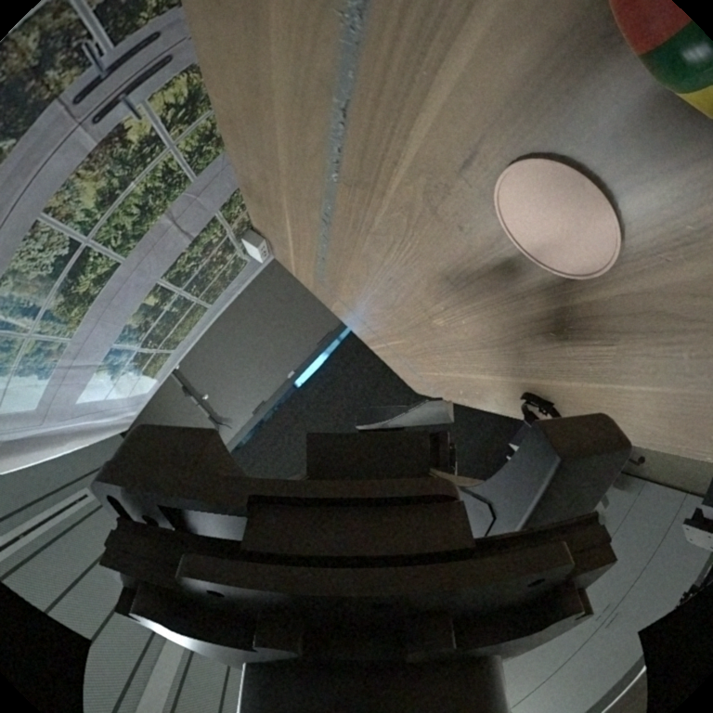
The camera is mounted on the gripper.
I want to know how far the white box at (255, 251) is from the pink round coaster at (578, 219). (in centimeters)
89.2cm.

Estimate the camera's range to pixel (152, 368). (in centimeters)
91.9cm.

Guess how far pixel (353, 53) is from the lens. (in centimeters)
16.4cm.

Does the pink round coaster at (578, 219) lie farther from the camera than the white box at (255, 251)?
Nope.

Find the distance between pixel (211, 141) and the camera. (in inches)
17.6in.

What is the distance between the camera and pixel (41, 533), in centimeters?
78.6cm.

